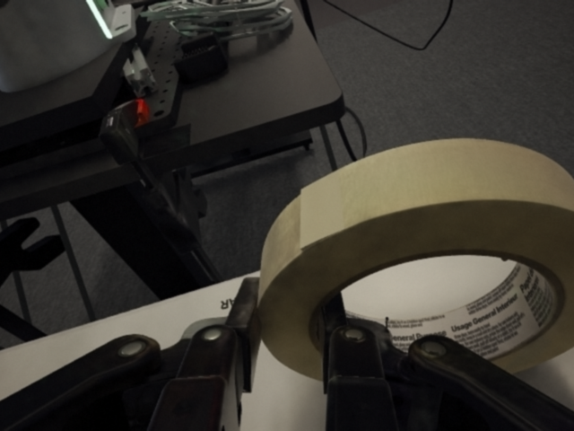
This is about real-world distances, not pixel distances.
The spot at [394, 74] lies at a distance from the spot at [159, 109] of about 1727 millimeters.
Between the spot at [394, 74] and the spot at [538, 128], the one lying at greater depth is the spot at [394, 74].
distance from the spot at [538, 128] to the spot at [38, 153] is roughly 1485 millimeters
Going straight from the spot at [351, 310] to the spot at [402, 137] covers 1394 millimeters.
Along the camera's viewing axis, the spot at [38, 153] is 373 millimeters out.
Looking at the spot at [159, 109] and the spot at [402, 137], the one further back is the spot at [402, 137].
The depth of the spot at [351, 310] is 200 millimeters.
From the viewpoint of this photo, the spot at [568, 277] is 100 millimeters away.
